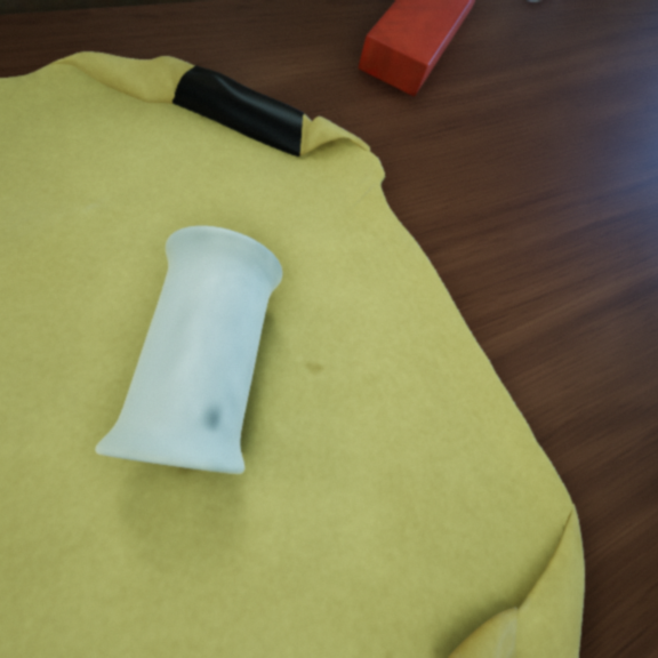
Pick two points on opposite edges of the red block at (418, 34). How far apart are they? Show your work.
True span ≈ 3.1 cm
Endpoints: (384, 13), (443, 51)
Span in the image = sqrt((443 - 384)^2 + (51 - 13)^2) = 70 px
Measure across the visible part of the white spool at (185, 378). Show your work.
True span ≈ 4.9 cm
Endpoints: (168, 465), (215, 227)
Span in the image = sqrt((215 - 168)^2 + (465 - 227)^2) = 243 px
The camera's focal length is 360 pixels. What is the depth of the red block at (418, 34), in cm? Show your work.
Depth = focal length * true span / span in the image = 360 * 3.1 / 70 = 15.9 cm
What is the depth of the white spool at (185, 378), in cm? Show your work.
Depth = focal length * true span / span in the image = 360 * 4.9 / 243 = 7.3 cm
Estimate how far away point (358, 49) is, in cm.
16.1
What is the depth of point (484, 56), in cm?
17.4
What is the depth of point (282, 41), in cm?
15.6
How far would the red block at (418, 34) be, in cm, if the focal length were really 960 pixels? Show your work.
Depth = focal length * true span / span in the image = 960 * 3.1 / 70 = 42.5 cm
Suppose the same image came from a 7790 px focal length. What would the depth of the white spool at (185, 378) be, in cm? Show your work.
Depth = focal length * true span / span in the image = 7790 * 4.9 / 243 = 157.1 cm
